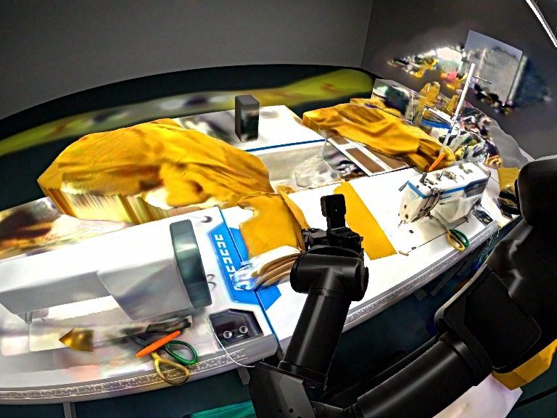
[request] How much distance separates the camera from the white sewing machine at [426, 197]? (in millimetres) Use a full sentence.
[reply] From the look of it, the white sewing machine at [426, 197] is 754 mm from the camera.
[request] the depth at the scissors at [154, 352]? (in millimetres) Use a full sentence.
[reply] Looking through the camera, the scissors at [154, 352] are about 519 mm away.
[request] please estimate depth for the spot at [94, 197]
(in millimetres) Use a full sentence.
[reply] The spot at [94, 197] has a depth from the camera of 919 mm.
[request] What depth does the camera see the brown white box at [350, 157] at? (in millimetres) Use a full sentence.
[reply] From the look of it, the brown white box at [350, 157] is 1289 mm from the camera.
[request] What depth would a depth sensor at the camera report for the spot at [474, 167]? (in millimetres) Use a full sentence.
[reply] The distance between the lens and the spot at [474, 167] is 907 mm.
